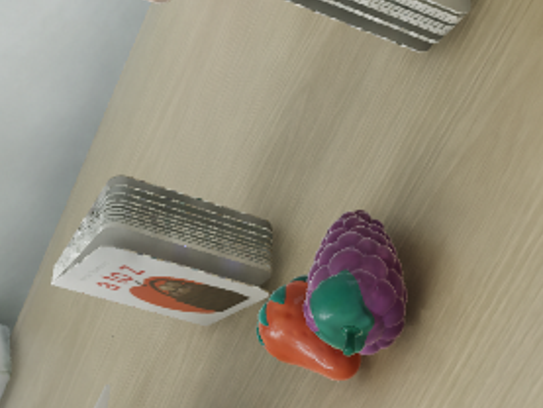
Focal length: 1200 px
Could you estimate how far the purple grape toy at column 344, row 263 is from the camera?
Seen from the camera, the purple grape toy at column 344, row 263 lies at a depth of 50.7 cm.
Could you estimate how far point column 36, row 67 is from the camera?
Seen from the camera, point column 36, row 67 lies at a depth of 109.7 cm.
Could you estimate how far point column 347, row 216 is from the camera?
Seen from the camera, point column 347, row 216 lies at a depth of 54.6 cm.
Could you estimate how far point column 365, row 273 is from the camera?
Seen from the camera, point column 365, row 273 lies at a depth of 50.3 cm.
